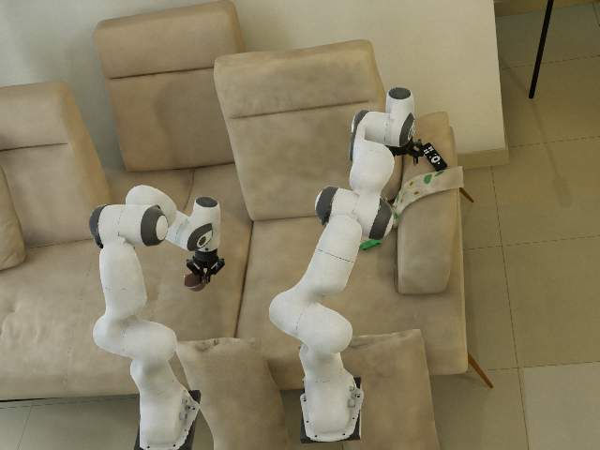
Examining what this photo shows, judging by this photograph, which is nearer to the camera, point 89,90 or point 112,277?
point 112,277

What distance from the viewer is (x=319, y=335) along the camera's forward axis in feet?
8.144

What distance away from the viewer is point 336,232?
2508 mm

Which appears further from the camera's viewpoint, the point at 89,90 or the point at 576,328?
the point at 89,90

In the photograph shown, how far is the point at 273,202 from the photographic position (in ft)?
11.300

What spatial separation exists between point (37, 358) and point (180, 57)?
1.223m

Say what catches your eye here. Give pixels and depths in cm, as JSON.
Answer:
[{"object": "pink cup", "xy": [190, 280], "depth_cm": 320.1}, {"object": "remote control", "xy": [429, 154], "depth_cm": 325.8}]

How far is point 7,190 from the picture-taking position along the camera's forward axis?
11.320ft

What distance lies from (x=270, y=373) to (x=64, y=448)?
883 mm

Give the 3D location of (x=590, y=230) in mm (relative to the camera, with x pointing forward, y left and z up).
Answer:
(3665, -1120, -20)

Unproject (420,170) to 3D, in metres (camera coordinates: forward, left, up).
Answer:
(3.251, -0.412, 0.188)

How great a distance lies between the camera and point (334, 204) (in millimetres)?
2581

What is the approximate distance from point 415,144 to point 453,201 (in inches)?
8.65

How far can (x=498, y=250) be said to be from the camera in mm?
3686

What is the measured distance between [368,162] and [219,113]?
121.5cm

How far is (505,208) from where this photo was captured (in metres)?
3.849

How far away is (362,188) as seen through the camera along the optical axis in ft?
8.526

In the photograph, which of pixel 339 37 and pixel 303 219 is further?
pixel 339 37
